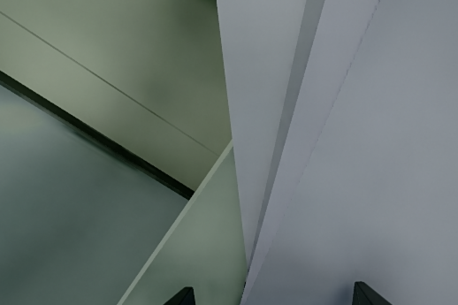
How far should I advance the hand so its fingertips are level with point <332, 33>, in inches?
Approximately 0.2 inches

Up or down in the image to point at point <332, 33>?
Up

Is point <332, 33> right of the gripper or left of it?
Right

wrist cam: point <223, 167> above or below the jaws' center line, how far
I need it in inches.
1.8 inches up

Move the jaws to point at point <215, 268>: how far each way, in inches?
0.9 inches left, 0.2 inches up

